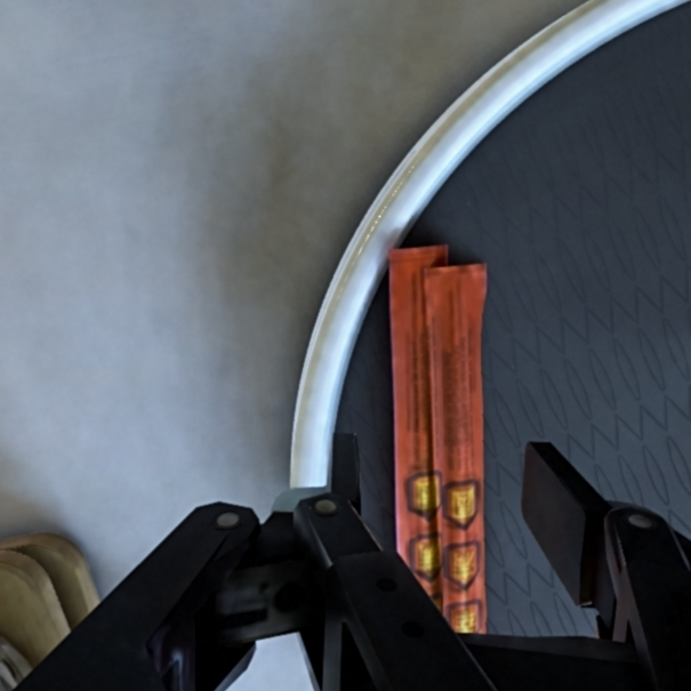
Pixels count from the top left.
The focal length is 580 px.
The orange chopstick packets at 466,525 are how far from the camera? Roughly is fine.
Around 25cm
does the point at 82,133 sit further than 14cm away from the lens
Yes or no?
Yes
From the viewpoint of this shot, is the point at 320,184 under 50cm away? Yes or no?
Yes
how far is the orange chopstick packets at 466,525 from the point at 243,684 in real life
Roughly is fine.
Around 14cm
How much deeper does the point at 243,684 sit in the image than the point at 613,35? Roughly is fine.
Around 10cm
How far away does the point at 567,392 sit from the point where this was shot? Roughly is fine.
Around 24cm
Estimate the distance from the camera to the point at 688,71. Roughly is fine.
Around 21cm
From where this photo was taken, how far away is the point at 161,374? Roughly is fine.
Around 27cm
